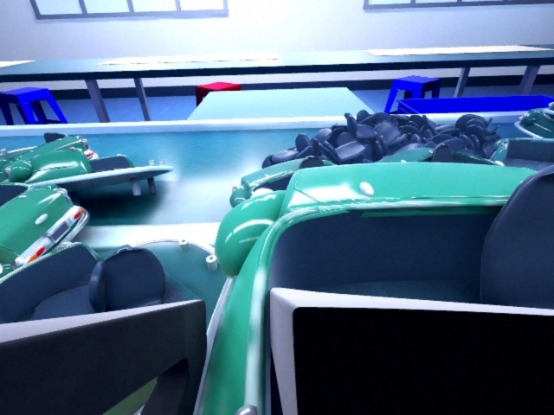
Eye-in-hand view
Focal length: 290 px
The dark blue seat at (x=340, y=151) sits forty-four centimetres from the camera.
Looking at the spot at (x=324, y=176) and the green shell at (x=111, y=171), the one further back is the green shell at (x=111, y=171).
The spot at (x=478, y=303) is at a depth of nine centimetres.
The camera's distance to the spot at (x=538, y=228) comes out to eight centimetres.
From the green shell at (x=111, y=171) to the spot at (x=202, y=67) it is one hundred forty centimetres.
